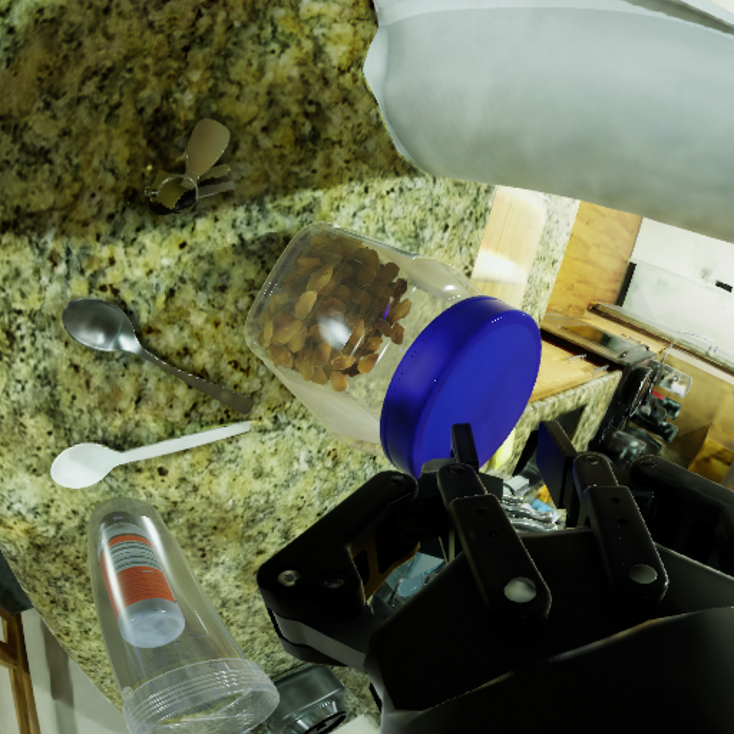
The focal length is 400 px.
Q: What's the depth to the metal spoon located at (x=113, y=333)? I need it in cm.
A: 23.3 centimetres
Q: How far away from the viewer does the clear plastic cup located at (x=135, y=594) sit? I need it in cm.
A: 19.7 centimetres
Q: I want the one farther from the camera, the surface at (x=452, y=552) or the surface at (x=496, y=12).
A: the surface at (x=496, y=12)
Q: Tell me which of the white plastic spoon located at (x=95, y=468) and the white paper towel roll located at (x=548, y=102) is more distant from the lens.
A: the white plastic spoon
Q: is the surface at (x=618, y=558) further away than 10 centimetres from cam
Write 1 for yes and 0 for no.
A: 0
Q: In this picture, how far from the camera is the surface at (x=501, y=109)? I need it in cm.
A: 19.3 centimetres
